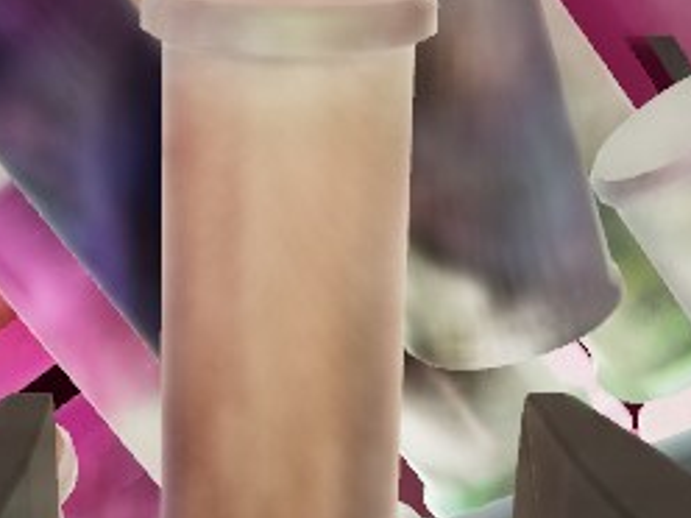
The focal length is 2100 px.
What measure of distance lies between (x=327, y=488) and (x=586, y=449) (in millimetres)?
24

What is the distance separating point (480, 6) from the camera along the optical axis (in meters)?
0.138

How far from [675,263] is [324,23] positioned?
41mm

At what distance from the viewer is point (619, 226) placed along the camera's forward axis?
0.161 metres

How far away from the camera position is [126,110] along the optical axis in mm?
140

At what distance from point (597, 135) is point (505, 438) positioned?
0.97 inches

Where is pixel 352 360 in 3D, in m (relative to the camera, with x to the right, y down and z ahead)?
(0.000, 0.006, 0.129)

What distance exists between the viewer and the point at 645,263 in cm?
16.2

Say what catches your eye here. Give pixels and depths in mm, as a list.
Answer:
- orange-brown spool (260,235): 126 mm

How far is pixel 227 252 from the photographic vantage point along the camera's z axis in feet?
0.416

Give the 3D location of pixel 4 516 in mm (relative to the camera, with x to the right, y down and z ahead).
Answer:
(-16, 12, 100)

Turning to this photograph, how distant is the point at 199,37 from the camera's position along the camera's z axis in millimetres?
123

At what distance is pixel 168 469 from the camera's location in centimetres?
13.4

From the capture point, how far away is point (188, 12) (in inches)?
4.84
